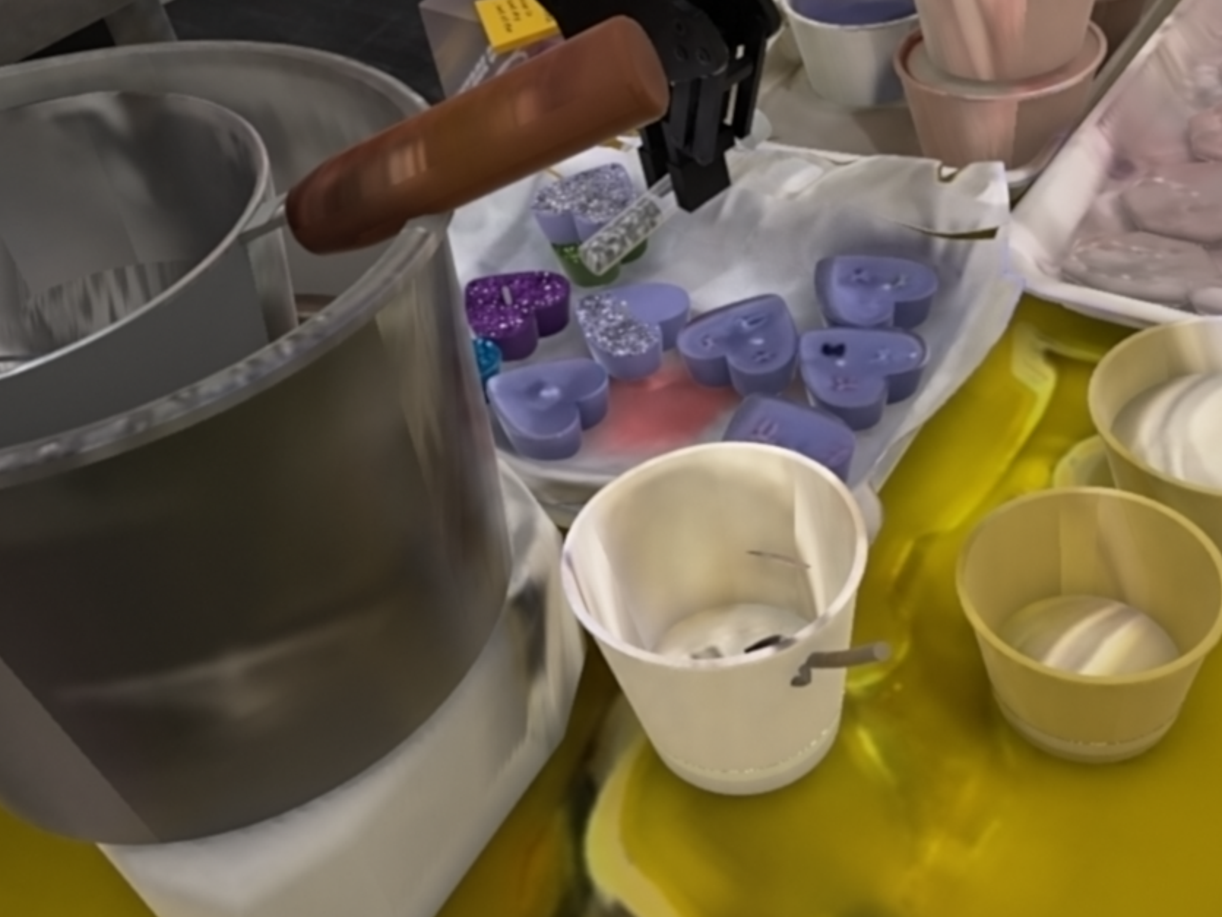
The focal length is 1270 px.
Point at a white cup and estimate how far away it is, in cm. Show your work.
Pixel: (665, 575)
Edges: (656, 457), (829, 748)
Size in the image = sqrt((829 - 656)^2 + (748 - 457)^2) = 339 px
Real size: about 7.8 cm
Distance = focal length * real size / size in the image = 1270 * 7.8 / 339 = 29.2 cm
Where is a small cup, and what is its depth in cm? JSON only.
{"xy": [1059, 581], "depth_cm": 30.6}
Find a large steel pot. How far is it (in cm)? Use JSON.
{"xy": [89, 677], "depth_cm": 21.0}
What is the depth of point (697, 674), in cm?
25.3
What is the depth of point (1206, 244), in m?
0.406
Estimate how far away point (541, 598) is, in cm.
29.2
